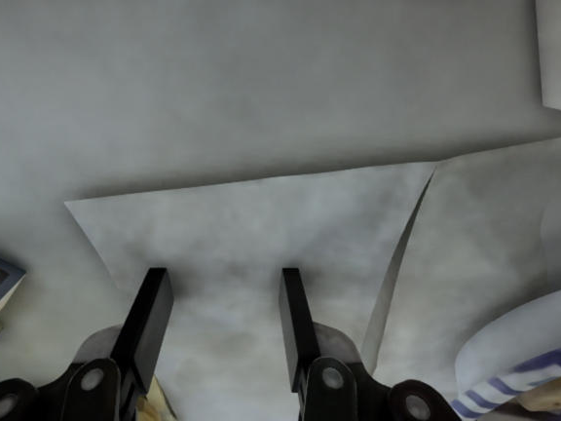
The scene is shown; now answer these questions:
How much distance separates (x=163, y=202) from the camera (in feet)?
0.26

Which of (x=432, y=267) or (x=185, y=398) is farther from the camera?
(x=185, y=398)

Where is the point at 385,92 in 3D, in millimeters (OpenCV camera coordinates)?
(28, -33, 77)

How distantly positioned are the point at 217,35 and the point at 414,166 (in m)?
0.07

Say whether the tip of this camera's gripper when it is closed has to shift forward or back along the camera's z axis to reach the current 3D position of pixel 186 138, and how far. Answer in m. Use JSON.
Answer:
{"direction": "back", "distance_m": 0.035}

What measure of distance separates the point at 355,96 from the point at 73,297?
0.462 feet

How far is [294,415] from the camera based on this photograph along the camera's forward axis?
18.6cm

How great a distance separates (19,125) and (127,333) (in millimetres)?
71

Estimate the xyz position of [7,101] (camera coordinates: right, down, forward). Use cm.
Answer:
(-7.9, -3.1, 6.4)

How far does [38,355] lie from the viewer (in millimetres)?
129

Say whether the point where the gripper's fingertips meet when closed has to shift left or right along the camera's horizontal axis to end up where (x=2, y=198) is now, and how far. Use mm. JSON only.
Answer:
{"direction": "left", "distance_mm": 74}

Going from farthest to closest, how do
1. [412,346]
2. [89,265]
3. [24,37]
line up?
1. [412,346]
2. [89,265]
3. [24,37]

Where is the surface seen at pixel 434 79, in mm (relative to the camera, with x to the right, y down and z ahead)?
(40, -35, 77)

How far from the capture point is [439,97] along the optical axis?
0.263ft

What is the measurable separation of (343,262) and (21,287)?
0.465 feet

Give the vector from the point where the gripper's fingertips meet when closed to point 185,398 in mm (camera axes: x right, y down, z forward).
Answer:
(-38, 92, 50)

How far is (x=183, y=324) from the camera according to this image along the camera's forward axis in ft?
0.40

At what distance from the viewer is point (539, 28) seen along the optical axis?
7.3 centimetres

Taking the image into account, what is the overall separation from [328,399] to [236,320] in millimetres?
67

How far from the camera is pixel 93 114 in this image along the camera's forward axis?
69 mm

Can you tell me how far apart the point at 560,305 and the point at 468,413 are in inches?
2.15

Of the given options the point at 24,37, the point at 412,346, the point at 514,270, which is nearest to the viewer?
the point at 24,37

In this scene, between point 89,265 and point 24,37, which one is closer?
point 24,37

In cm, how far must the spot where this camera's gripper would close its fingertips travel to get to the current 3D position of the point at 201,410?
13.0

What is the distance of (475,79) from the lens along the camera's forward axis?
7.9 centimetres

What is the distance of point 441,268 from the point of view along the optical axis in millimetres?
115

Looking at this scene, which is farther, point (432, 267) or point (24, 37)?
point (432, 267)
